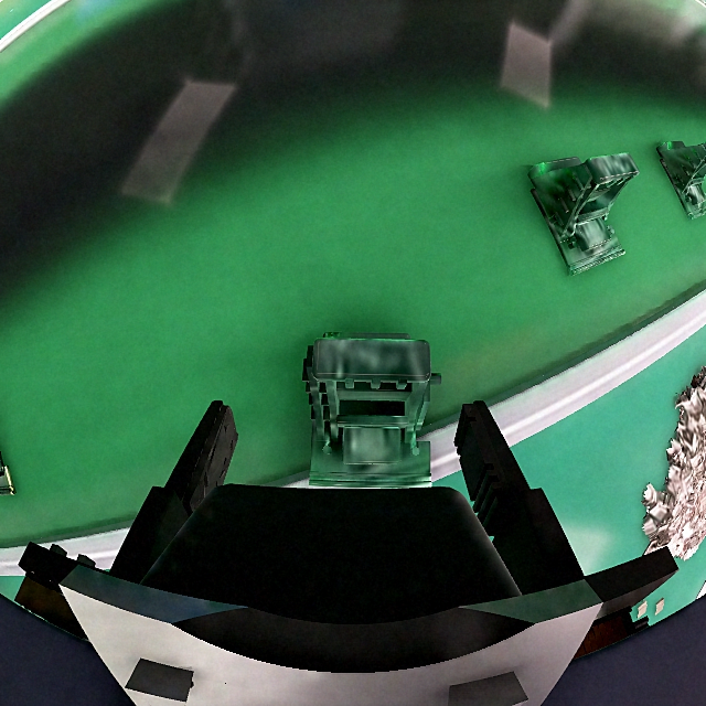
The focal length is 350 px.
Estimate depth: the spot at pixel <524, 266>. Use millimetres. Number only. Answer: 187
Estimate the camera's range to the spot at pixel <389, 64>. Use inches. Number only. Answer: 7.6
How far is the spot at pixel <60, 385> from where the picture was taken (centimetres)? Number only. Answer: 17.4
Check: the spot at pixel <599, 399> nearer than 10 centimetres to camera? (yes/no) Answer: no
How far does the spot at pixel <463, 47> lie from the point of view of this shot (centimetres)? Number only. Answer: 19.5
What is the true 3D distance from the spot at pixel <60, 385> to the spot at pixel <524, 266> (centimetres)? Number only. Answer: 29.8
